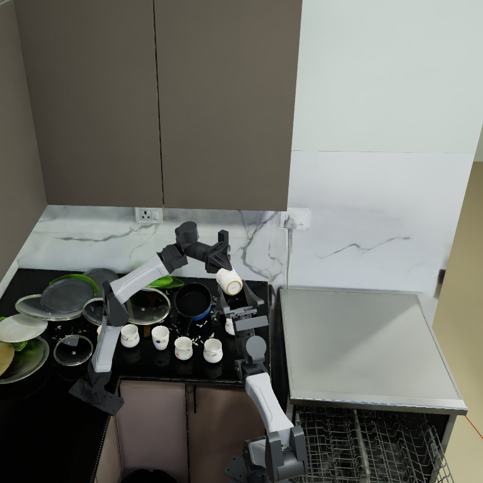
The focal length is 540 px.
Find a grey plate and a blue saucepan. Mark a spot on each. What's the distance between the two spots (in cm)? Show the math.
Grey plate: at (55, 297), depth ≈ 229.7 cm
Blue saucepan: at (199, 304), depth ≈ 224.0 cm
Difference across the image ≈ 61.4 cm
Depth difference = 229.7 − 224.0 = 5.7 cm
Total distance = √(difference across the image² + depth difference²) = √(61.4² + 5.7²) = 61.7 cm
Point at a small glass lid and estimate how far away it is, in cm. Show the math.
Location: (71, 349)
Edge pixels: (53, 350), (93, 350)
Span in the image = 93 − 53 = 40 px
Real span ≈ 14.7 cm
Depth = focal length × real span / span in the image = 540 × 14.7 / 40 = 198.4 cm
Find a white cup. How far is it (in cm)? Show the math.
Location: (227, 280)
Edge pixels: (221, 268), (237, 293)
Span in the image = √((237 − 221)² + (293 − 268)²) = 30 px
Real span ≈ 8.8 cm
Depth = focal length × real span / span in the image = 540 × 8.8 / 30 = 158.4 cm
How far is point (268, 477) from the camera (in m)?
1.574
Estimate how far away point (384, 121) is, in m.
2.016
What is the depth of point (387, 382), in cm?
190.9
